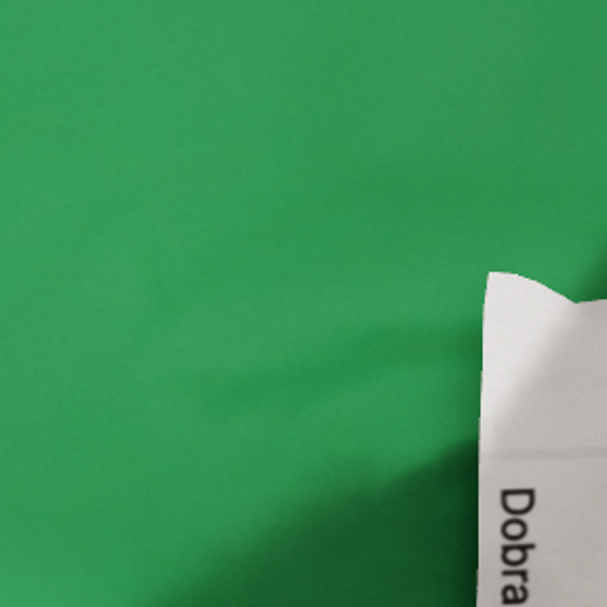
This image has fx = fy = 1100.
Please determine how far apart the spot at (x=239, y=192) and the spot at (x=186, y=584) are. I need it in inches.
approximately 2.8 inches
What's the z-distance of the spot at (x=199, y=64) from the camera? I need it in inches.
approximately 7.5 inches
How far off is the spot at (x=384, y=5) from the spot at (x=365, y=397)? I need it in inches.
approximately 2.7 inches
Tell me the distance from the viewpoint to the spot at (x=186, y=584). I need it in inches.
approximately 8.0 inches
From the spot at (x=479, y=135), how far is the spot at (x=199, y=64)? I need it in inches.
approximately 1.9 inches
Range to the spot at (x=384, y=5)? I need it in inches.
approximately 7.6 inches
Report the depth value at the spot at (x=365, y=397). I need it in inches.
approximately 7.7 inches
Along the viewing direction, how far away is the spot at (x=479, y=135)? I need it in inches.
approximately 7.4 inches
